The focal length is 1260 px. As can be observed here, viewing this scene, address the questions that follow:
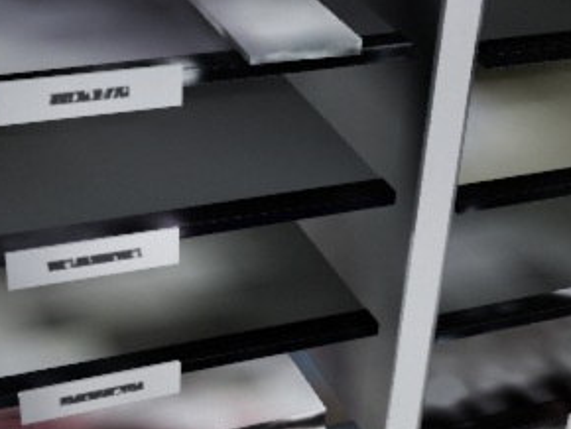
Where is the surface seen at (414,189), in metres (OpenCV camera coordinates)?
(0.050, -0.009, 0.486)

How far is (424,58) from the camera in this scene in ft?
1.520

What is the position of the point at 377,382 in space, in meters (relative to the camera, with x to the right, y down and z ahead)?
(0.040, 0.073, 0.545)

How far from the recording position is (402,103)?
0.485 m

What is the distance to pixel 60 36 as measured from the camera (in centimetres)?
45.8

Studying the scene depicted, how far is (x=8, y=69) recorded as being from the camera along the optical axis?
1.412 ft

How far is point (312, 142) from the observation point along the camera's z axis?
536mm

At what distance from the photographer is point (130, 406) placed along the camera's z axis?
1.738 ft

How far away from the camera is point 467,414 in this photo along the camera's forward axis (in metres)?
0.587

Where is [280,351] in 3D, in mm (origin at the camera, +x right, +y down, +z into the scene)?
(-2, 57, 519)

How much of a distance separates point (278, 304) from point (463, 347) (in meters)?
0.133

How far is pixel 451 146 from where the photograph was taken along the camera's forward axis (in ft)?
1.575

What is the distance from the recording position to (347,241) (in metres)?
0.553

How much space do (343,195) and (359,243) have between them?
5.1cm
